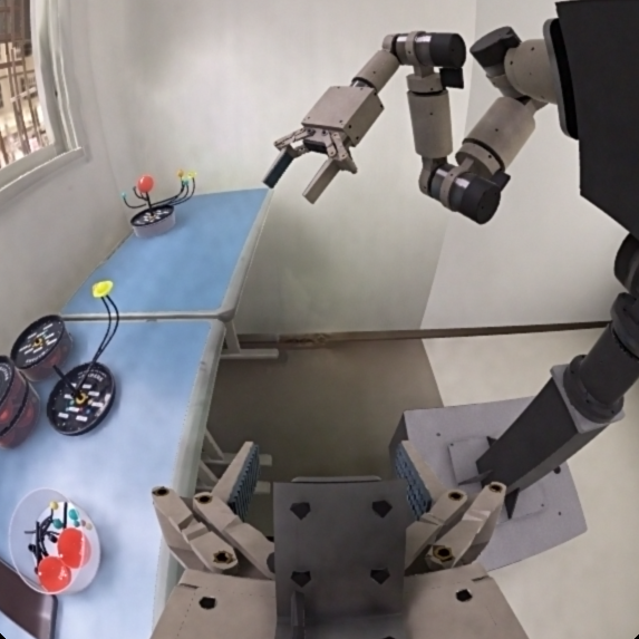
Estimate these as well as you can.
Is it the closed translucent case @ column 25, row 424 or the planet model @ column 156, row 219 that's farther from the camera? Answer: My answer is the planet model.
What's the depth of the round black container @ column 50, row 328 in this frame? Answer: Depth: 15.9in.
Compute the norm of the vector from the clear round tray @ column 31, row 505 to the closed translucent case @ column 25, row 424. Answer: The distance is about 5.2in.
